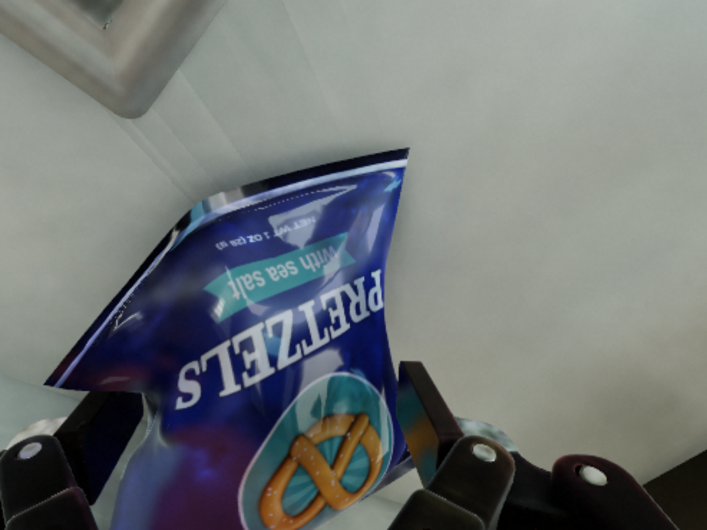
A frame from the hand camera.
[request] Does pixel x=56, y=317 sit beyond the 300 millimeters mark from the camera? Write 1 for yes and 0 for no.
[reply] 0
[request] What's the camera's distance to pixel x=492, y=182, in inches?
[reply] Depth: 6.7 inches.
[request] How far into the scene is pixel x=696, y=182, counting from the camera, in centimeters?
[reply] 20.6 centimeters.
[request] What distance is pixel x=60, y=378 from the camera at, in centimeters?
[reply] Maybe 9.0 centimeters.
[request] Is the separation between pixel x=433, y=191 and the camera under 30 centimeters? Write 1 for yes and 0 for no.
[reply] 1
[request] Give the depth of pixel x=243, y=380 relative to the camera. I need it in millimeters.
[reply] Roughly 106 millimeters from the viewpoint.
